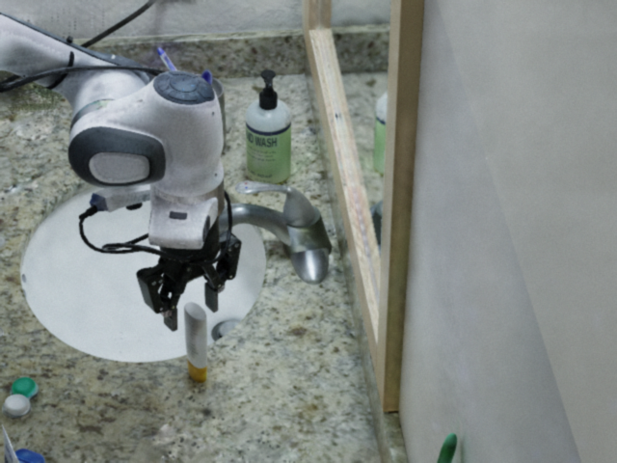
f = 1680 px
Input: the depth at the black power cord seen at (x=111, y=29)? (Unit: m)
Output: 2.57 meters.
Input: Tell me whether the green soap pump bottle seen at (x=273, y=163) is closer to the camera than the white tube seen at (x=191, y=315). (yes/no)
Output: No.
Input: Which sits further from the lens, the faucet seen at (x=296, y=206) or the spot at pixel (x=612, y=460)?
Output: The faucet seen at (x=296, y=206).
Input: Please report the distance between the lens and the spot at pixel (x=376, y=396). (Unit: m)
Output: 2.09 meters.
